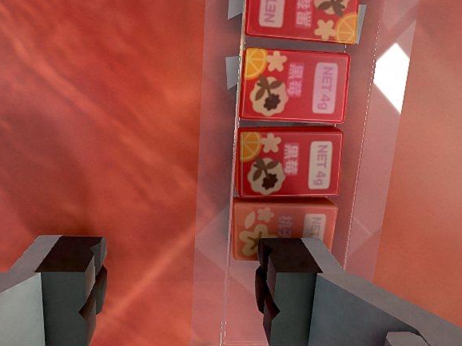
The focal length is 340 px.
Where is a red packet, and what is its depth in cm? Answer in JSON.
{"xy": [272, 97], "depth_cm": 7.8}
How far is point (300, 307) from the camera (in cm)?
7.0
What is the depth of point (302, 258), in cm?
7.4
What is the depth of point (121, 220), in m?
0.091
